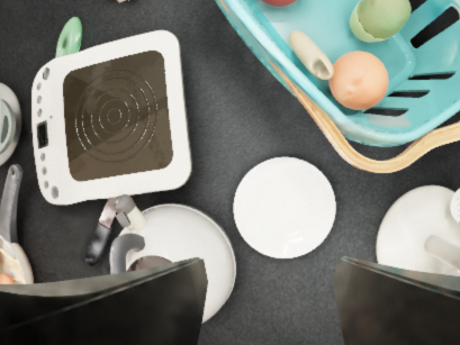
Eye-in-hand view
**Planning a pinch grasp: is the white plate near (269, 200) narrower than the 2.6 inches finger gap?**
nope

